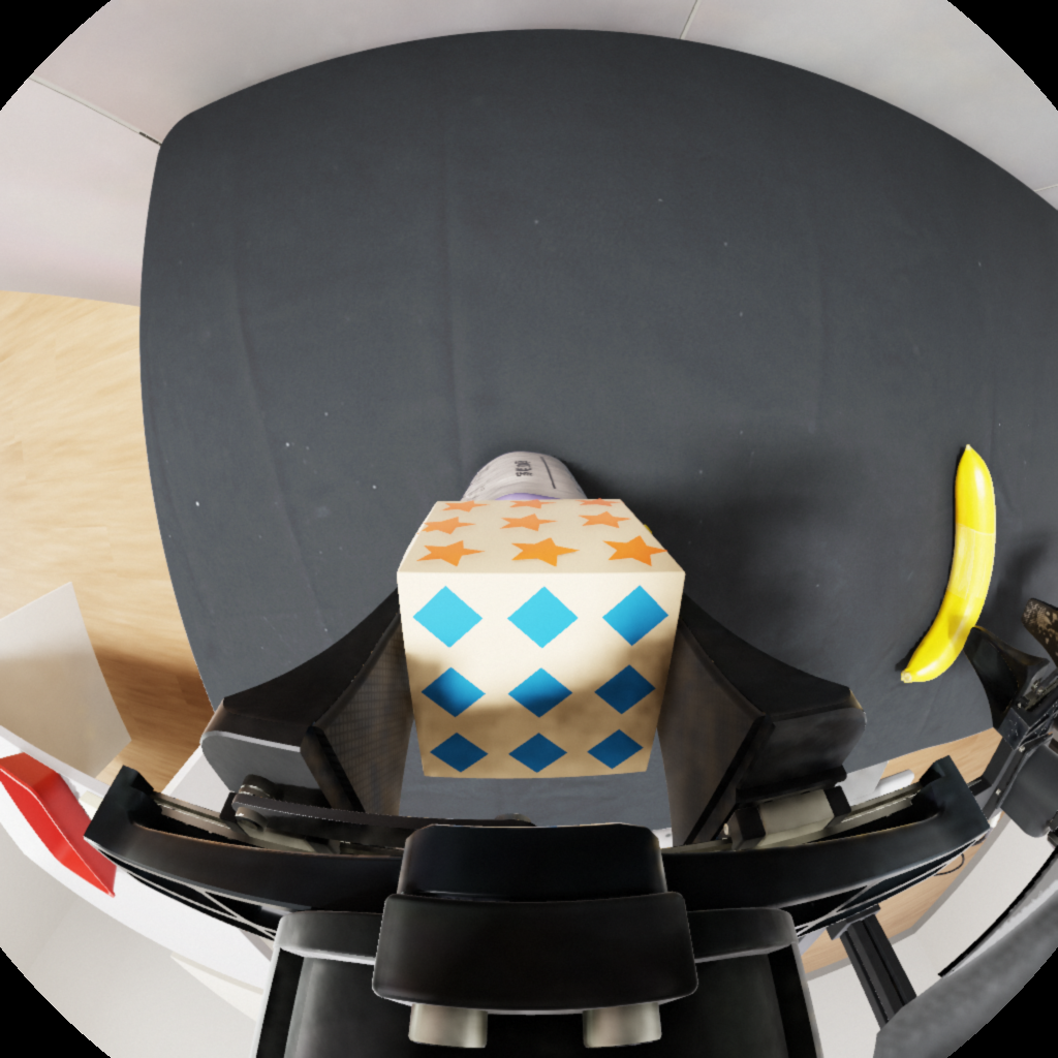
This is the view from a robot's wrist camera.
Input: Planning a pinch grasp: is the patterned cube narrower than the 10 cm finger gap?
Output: Yes.
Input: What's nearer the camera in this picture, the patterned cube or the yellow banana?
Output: patterned cube
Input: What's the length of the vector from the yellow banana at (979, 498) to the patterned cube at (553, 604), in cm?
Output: 34.3
